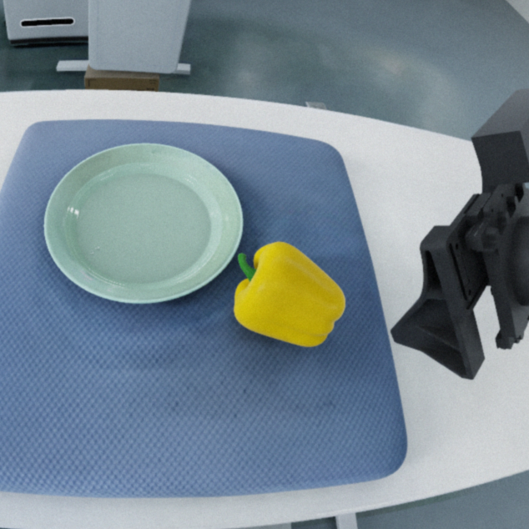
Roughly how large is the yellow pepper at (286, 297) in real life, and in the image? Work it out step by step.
Real span ≈ 7.7 cm
Edge pixels: (274, 338), (300, 252)
Apparent span = √((300 - 274)² + (338 - 252)²) = 90 px
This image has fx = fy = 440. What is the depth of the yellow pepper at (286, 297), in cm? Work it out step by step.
Distance from the camera = focal length · real span / apparent span = 440 · 7.7 / 90 = 37.6 cm
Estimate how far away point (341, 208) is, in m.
0.514
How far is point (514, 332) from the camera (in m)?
0.240
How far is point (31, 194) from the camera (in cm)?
41.8
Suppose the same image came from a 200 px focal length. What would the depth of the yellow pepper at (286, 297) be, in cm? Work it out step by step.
Distance from the camera = focal length · real span / apparent span = 200 · 7.7 / 90 = 17.1 cm
